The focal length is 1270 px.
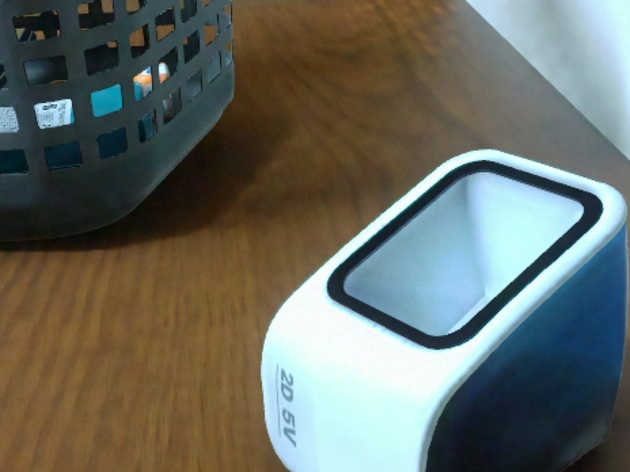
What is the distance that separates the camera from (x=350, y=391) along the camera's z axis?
0.40 meters

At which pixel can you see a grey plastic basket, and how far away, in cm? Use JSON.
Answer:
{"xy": [144, 167], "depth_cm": 66.4}

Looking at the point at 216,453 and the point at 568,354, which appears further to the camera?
the point at 216,453

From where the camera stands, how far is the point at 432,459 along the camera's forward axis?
0.38 m

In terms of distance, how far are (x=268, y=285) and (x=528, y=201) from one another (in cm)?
18.6

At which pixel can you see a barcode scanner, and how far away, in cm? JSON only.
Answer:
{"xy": [523, 297], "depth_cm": 39.4}

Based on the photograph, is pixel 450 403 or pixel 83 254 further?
pixel 83 254

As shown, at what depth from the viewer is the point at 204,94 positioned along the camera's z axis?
73.8 cm

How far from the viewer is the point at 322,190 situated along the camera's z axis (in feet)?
2.30

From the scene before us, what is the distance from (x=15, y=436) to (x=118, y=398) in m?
0.04

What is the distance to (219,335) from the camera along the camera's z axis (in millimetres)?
557

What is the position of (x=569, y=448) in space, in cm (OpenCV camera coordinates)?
(8.5, 7.1, 42.2)

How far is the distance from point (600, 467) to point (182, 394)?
0.17 metres

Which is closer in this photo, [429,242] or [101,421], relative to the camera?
[429,242]

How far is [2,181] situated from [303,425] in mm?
275

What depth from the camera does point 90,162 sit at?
0.64 metres

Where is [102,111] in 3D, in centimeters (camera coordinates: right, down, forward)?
(-11.2, -6.6, 67.6)

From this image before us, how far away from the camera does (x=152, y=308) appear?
1.935ft

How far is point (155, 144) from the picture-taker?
0.67 metres
